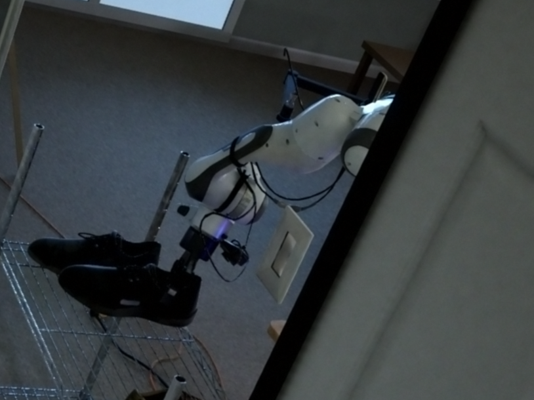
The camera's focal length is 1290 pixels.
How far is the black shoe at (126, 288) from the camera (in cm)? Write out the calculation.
Real size ≈ 31.1 cm
Opposite edges: (57, 277), (198, 301)
Apparent size = √((198 − 57)² + (301 − 277)²) = 143 px
Distance from the camera = focal length × real size / apparent size = 1290 × 31.1 / 143 = 280.6 cm
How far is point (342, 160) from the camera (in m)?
2.40
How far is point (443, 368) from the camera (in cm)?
151.3
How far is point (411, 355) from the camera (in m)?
1.56
